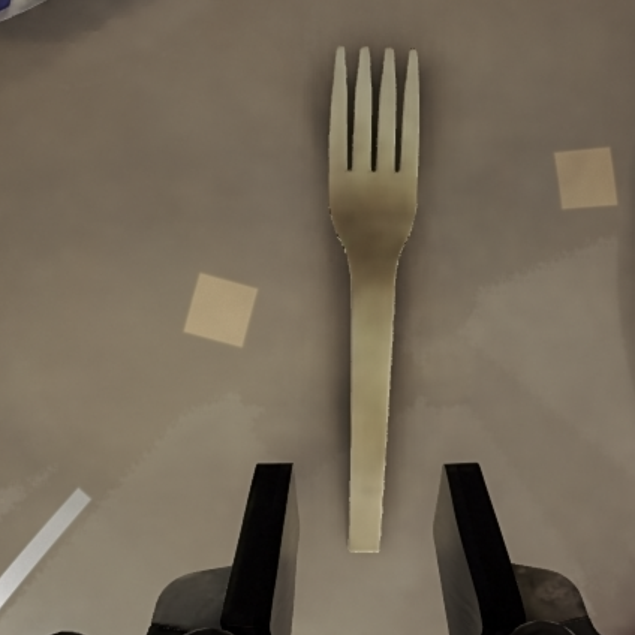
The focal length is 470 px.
[request] Could you estimate how far the cream plastic fork seen at (x=378, y=228) is from the camera?
[reply] 12.4 centimetres
[request] At what distance from the camera does point (x=261, y=21) appear?
[reply] 12.1 centimetres
[request] Depth reading at point (x=86, y=541)?
[reply] 15.1 centimetres
[request] Say the depth of point (x=104, y=74).
[reply] 12.6 centimetres
[request] I want to know how far point (x=586, y=47) is from the camera.
[reply] 11.5 centimetres
[request] How far away from the viewer does point (x=508, y=3) sit?
[reply] 11.5 centimetres
[request] Depth reading at point (x=586, y=217)?
[reply] 12.3 centimetres
